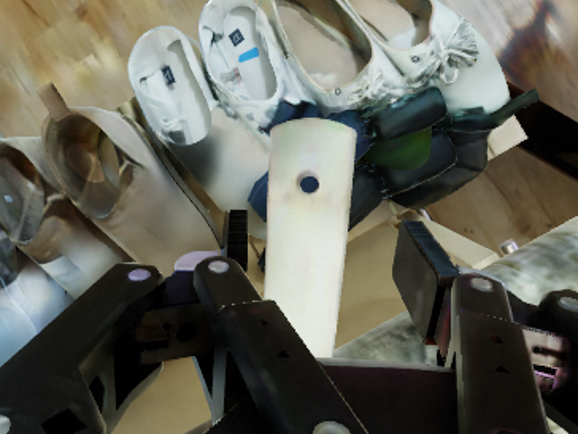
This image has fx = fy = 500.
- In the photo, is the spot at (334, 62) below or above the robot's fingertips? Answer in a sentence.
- The spot at (334, 62) appears above the robot's fingertips in the photo.
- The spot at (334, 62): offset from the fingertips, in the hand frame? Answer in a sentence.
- The move is 6.5 centimetres to the right, 1.6 centimetres up and 39.6 centimetres forward.
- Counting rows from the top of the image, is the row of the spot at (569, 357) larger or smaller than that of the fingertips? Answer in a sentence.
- The row number is larger for the spot at (569, 357).
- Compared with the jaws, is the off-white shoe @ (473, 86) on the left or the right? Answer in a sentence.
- The answer is right.
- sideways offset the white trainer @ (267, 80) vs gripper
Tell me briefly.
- Something like 0.5 centimetres to the left.
